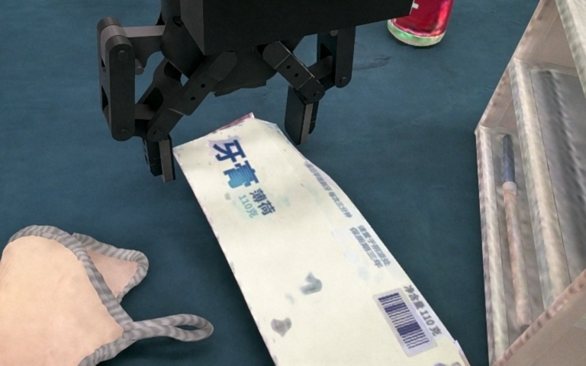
The white paper box located at (320, 291) — depth (mm)? Just the number.
273

Seen from the camera, which is farther off, pixel (285, 285) or pixel (476, 48)?
pixel (476, 48)

Estimate the distance between the camera and pixel (424, 312). Measure in mm. Just the number.
276

Would pixel (313, 187) be farther from the viewpoint than pixel (68, 290)? Write 1 for yes and 0 for no.
1

More than 200 mm between the camera and pixel (191, 98)? Write 1 for yes and 0 for no.
1

